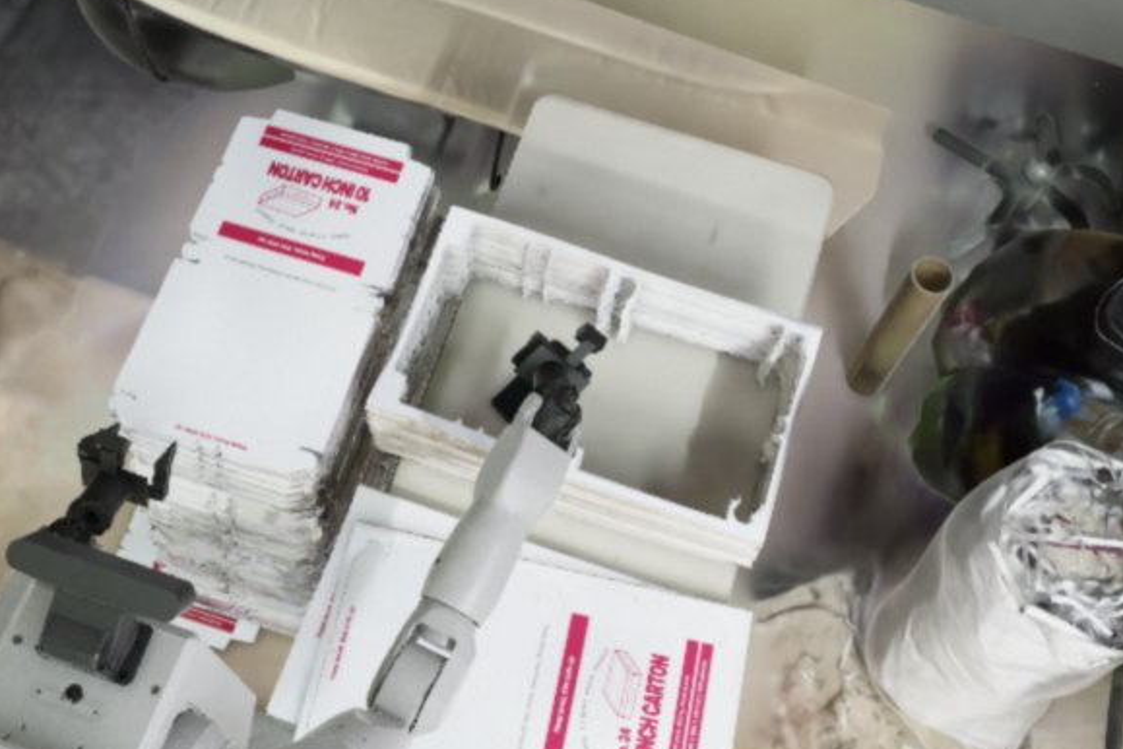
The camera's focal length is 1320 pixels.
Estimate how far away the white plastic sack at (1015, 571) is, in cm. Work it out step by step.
Physical span ≈ 39.0 cm
Endpoints: (959, 502), (1101, 677)
Span in pixels = √((1101 − 959)² + (677 − 502)²) = 225 px
Distance = focal length × physical span / span in pixels = 1320 × 39.0 / 225 = 228.8 cm
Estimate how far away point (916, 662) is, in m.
2.624
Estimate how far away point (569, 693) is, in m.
2.022
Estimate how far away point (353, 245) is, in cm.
219.2
